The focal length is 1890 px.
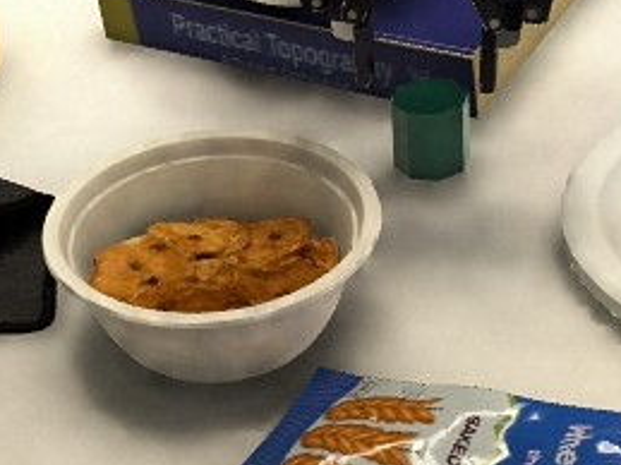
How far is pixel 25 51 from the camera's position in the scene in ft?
3.695

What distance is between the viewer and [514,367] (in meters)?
0.863

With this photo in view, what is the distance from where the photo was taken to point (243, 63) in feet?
3.580

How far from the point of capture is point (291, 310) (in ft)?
2.723

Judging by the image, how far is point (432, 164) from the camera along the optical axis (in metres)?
0.981

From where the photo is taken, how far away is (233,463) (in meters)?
0.820

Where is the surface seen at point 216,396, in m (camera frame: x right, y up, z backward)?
(-0.042, -0.074, -0.857)

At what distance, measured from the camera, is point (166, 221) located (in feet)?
2.996

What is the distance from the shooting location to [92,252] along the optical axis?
89.4 centimetres

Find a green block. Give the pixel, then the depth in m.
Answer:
[423, 113], 0.966 m
